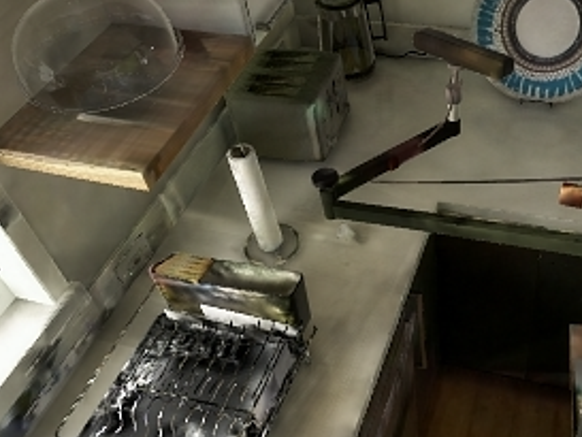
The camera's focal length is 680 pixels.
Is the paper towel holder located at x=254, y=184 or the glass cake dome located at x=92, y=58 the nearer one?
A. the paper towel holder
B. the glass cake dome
B
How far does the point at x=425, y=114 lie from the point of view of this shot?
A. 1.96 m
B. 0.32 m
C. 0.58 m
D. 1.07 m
A
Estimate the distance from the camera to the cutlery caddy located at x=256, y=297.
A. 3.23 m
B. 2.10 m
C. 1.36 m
C
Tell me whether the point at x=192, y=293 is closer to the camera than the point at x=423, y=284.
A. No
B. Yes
B
